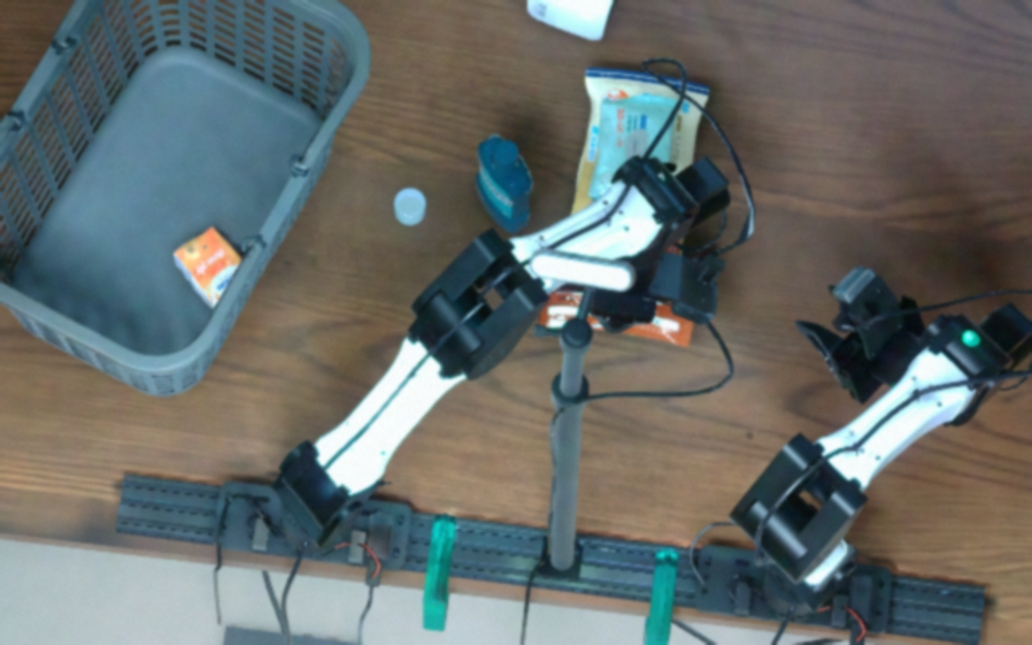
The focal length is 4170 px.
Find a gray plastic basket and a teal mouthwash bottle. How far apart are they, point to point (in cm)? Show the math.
Gray plastic basket: pixel (124, 292), depth ≈ 438.6 cm
Teal mouthwash bottle: pixel (511, 181), depth ≈ 431.6 cm
Gap in the image plane ≈ 42.3 cm
Depth gap = 438.6 − 431.6 = 7.0 cm
Straight-line distance = √(gap in the image plane² + depth gap²) = √(42.3² + 7.0²) = 42.9 cm
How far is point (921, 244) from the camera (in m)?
4.452
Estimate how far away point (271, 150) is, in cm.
443.8
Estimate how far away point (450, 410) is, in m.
4.384
